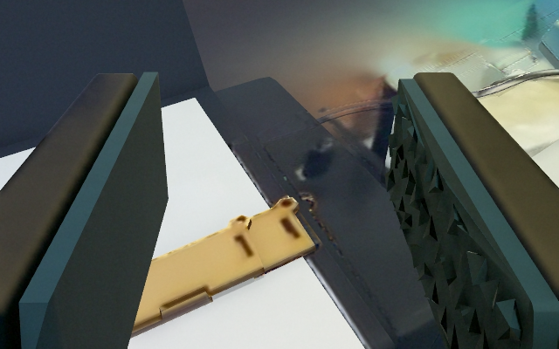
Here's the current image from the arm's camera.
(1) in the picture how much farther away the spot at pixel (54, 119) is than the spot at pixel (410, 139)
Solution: 23.1 cm.
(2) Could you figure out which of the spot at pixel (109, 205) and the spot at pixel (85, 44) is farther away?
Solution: The spot at pixel (85, 44).
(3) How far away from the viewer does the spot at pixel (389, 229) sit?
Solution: 24.6 cm.
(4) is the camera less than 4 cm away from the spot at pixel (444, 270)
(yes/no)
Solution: No.
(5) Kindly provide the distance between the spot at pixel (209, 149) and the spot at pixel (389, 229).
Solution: 8.4 cm.
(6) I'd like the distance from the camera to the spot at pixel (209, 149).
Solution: 28.0 cm.
